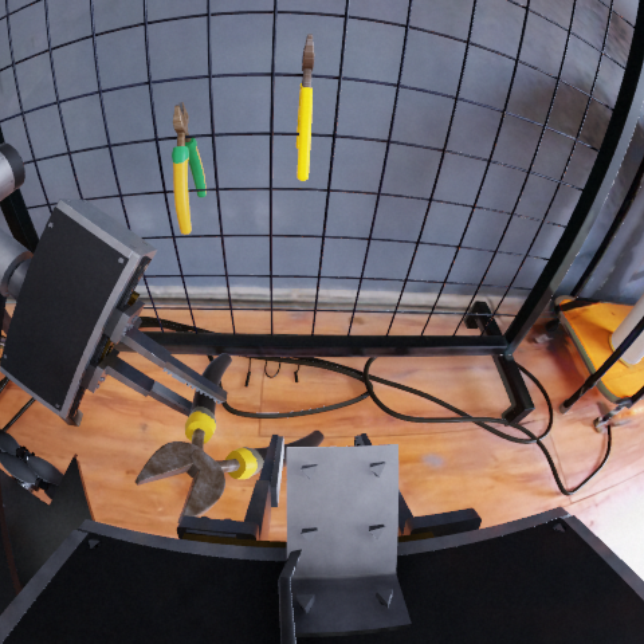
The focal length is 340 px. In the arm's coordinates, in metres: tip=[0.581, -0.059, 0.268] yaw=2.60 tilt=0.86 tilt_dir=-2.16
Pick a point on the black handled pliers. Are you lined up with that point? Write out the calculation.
Black handled pliers: at (247, 460)
Spot straight below the gripper: (296, 528)
Gap right in the image ~ -0.046 m
Gap up in the image ~ 0.001 m
Image right, in the arm's axes = (cos(yaw), sin(yaw)) = (cos(2.60), sin(2.60)) = (-0.857, 0.516)
Image up, in the arm's axes = (-sin(yaw), cos(yaw)) = (-0.516, -0.857)
Move = gap right * image right + gap up * image up = -0.046 * (-0.857, 0.516) + 0.001 * (-0.516, -0.857) = (0.039, -0.025) m
New position = tip + move = (0.581, -0.059) + (0.039, -0.025) = (0.620, -0.084) m
Length of the move = sqrt(0.039**2 + (-0.025)**2) = 0.046 m
Lined up (within 0.02 m)? 0.046 >= 0.02, so no
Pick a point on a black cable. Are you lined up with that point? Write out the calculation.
Black cable: at (299, 412)
Spot straight below the gripper: (296, 528)
Gap right in the image ~ 0.003 m
Gap up in the image ~ 0.203 m
Image right, in the arm's axes = (cos(yaw), sin(yaw)) = (cos(2.60), sin(2.60)) = (-0.857, 0.516)
Image up, in the arm's axes = (-sin(yaw), cos(yaw)) = (-0.516, -0.857)
Move = gap right * image right + gap up * image up = 0.003 * (-0.857, 0.516) + 0.203 * (-0.516, -0.857) = (-0.107, -0.172) m
New position = tip + move = (0.581, -0.059) + (-0.107, -0.172) = (0.474, -0.231) m
Length of the move = sqrt((-0.107)**2 + (-0.172)**2) = 0.203 m
Lined up (within 0.02 m)? 0.203 >= 0.02, so no
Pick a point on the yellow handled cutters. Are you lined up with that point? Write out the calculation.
Yellow handled cutters: at (303, 140)
Spot straight below the gripper: (296, 528)
Gap right in the image ~ -0.014 m, after correcting for the viewing angle (in raw pixels, the point is right of the landing spot)
Gap up in the image ~ 0.258 m
Image right, in the arm's axes = (cos(yaw), sin(yaw)) = (cos(2.60), sin(2.60)) = (-0.857, 0.516)
Image up, in the arm's axes = (-sin(yaw), cos(yaw)) = (-0.516, -0.857)
Move = gap right * image right + gap up * image up = -0.014 * (-0.857, 0.516) + 0.258 * (-0.516, -0.857) = (-0.121, -0.228) m
New position = tip + move = (0.581, -0.059) + (-0.121, -0.228) = (0.460, -0.287) m
Length of the move = sqrt((-0.121)**2 + (-0.228)**2) = 0.258 m
Lined up (within 0.02 m)? 0.258 >= 0.02, so no
